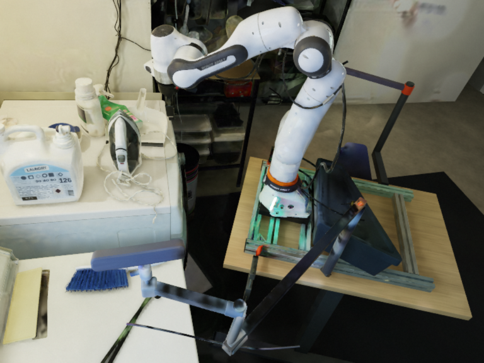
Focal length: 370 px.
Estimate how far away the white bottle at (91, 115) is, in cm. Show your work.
Physical size ≈ 10.2 cm
Opposite edges: (78, 118), (102, 113)
Size in pixels = √((102 − 78)² + (118 − 113)²) = 25 px
Depth = focal length × physical size / size in pixels = 370 × 10.2 / 25 = 151.0 cm
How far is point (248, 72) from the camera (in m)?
2.206
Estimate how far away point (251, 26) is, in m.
1.038
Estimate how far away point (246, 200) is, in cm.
158.7
